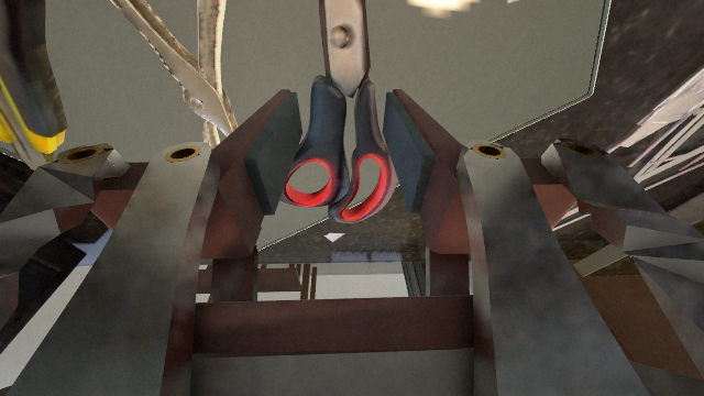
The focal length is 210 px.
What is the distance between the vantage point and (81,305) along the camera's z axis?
19 millimetres

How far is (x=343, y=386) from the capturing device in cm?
1.9

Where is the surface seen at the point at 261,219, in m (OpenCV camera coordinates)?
(-0.026, 0.006, 0.061)

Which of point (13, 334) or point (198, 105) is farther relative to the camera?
point (13, 334)

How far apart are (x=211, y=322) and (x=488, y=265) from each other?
0.098 feet

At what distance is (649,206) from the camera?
0.031 meters

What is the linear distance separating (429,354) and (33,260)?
41.2cm

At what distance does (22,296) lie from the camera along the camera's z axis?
0.731 feet

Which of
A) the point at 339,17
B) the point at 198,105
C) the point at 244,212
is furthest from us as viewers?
the point at 198,105

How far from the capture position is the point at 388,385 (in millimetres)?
19

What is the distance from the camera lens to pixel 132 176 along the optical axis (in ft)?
0.139

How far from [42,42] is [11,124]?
2.82 inches

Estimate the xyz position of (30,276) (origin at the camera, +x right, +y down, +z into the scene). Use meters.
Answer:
(-0.343, 0.084, 0.228)

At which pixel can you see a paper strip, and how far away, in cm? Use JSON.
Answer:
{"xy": [695, 153], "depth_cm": 20.4}

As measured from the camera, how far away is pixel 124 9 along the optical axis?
10.4cm

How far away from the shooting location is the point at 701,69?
0.153 meters

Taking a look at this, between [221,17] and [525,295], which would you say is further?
[221,17]

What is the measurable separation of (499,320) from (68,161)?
0.068 metres
